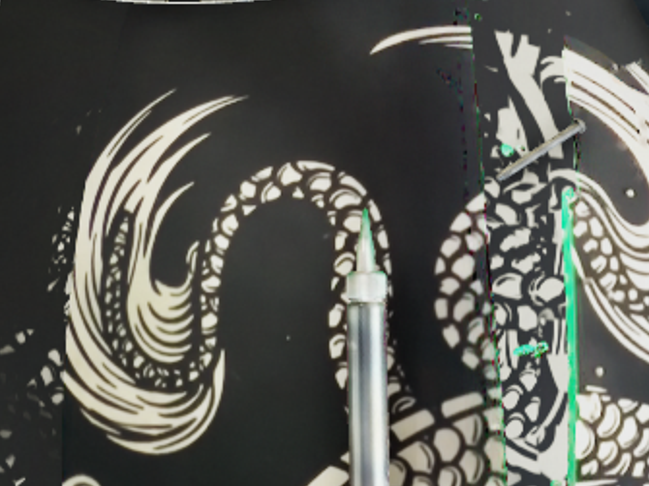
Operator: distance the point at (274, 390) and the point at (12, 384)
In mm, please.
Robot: 95
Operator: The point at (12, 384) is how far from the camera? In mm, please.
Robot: 169
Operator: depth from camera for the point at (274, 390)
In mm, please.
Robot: 160
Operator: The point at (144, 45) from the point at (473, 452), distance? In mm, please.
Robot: 176
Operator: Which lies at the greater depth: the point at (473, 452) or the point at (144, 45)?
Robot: point at (144, 45)
